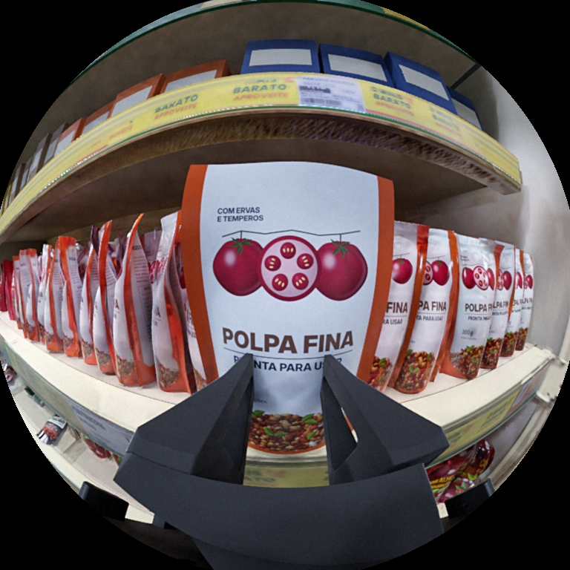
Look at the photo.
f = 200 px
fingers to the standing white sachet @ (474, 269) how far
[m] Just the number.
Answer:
0.243
